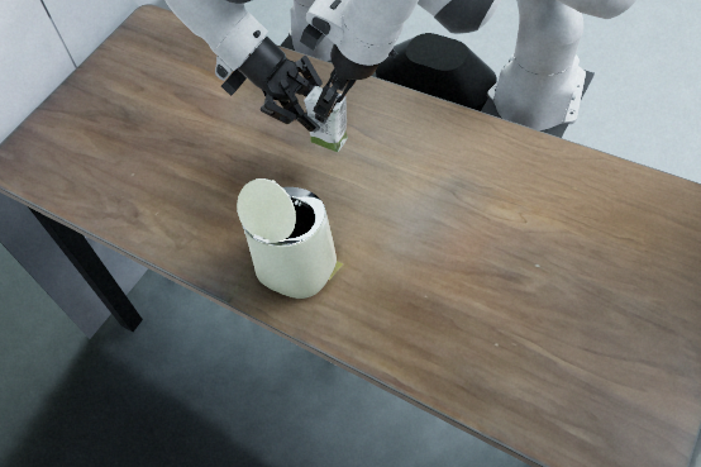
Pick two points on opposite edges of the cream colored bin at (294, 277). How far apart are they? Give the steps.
Physical span ≈ 13.3 cm
Edge pixels: (251, 254), (331, 232)
Span in pixels = √((331 − 251)² + (254 − 232)²) = 83 px
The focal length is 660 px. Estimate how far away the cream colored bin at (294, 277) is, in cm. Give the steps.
Distance from the camera = focal length × physical span ÷ span in pixels = 660 × 13.3 ÷ 83 = 105.8 cm
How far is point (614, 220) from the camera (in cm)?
112.7
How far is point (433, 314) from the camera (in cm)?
107.5
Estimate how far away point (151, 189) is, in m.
1.286
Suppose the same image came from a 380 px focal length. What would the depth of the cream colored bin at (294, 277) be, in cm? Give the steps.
Distance from the camera = focal length × physical span ÷ span in pixels = 380 × 13.3 ÷ 83 = 60.9 cm
